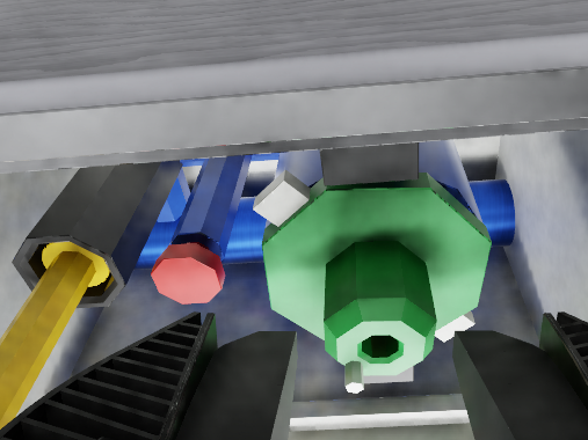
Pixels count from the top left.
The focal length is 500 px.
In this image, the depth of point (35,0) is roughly 10.5 cm.
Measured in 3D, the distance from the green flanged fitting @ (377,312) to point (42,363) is 8.4 cm.
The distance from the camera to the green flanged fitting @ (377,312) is 10.8 cm.
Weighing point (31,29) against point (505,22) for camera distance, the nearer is point (505,22).
